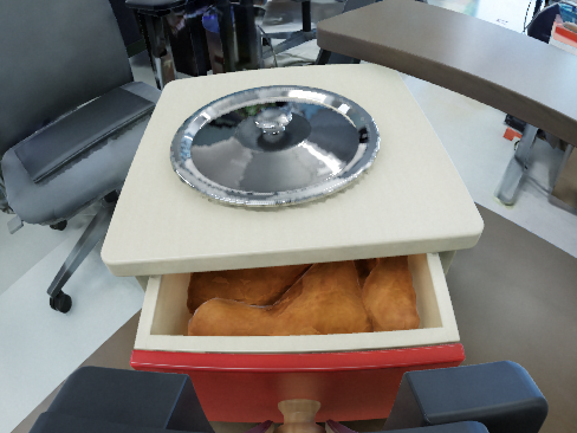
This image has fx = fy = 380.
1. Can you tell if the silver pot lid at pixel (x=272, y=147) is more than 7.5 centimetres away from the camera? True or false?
true
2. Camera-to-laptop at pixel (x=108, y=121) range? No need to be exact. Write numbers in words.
eighty-six centimetres
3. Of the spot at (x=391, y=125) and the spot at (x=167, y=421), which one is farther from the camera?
the spot at (x=391, y=125)
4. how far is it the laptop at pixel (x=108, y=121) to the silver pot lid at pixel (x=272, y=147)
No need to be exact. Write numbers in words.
eighty-five centimetres
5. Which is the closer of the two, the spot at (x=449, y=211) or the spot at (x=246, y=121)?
the spot at (x=449, y=211)
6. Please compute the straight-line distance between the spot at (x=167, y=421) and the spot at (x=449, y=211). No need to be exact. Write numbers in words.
thirteen centimetres
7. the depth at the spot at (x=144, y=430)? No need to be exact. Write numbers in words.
four centimetres
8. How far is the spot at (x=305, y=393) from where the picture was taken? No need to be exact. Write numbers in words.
thirteen centimetres
